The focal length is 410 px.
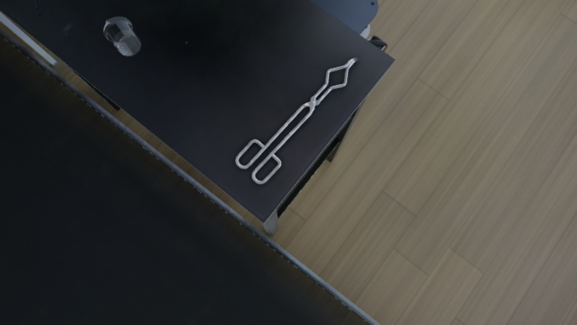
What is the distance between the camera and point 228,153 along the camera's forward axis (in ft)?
2.44

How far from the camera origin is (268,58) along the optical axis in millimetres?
790

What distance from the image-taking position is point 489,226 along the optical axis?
1465 millimetres

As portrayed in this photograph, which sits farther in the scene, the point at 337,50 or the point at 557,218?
the point at 557,218

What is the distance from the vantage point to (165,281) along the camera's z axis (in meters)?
1.41

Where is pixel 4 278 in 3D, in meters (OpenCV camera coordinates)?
(-0.977, 0.399, 1.399)

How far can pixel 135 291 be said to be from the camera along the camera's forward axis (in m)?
1.40

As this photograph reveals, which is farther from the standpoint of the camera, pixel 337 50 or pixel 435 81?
pixel 435 81

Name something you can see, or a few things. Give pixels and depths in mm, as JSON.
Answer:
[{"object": "clear glass beaker", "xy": [122, 28], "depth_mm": 771}]

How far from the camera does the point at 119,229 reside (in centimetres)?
144.4

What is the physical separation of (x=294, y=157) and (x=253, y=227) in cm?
62.8

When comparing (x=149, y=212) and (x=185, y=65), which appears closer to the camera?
(x=185, y=65)

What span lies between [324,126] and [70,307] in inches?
45.63

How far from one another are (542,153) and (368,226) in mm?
724

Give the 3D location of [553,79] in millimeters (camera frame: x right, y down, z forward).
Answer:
(1041, -326, 1602)

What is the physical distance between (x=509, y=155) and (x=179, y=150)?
1.29m

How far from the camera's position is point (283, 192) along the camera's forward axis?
2.395 ft

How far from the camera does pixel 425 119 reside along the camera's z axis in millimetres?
1555
